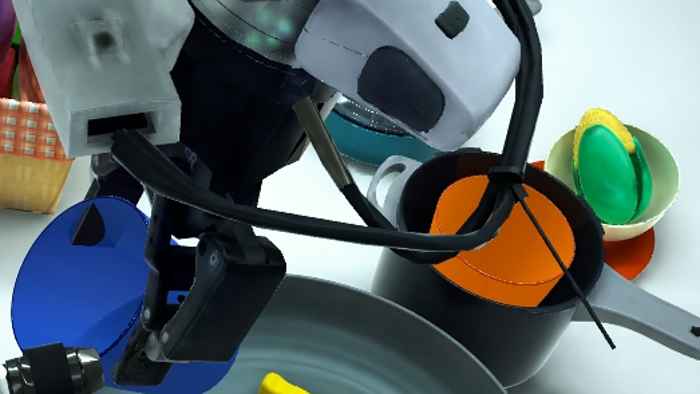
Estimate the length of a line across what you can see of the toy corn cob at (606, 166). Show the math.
Physical span: about 4.4 cm
Edges: (572, 173), (646, 158)
Apparent span = sqrt((646 - 572)^2 + (173 - 158)^2) = 76 px
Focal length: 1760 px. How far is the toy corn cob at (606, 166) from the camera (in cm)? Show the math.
Distance from the camera = focal length * physical span / apparent span = 1760 * 4.4 / 76 = 101.9 cm
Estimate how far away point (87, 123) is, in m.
0.552
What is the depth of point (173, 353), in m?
0.665
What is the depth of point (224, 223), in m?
0.654
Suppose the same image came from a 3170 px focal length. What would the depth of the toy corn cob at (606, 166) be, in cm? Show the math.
Distance from the camera = focal length * physical span / apparent span = 3170 * 4.4 / 76 = 183.5 cm
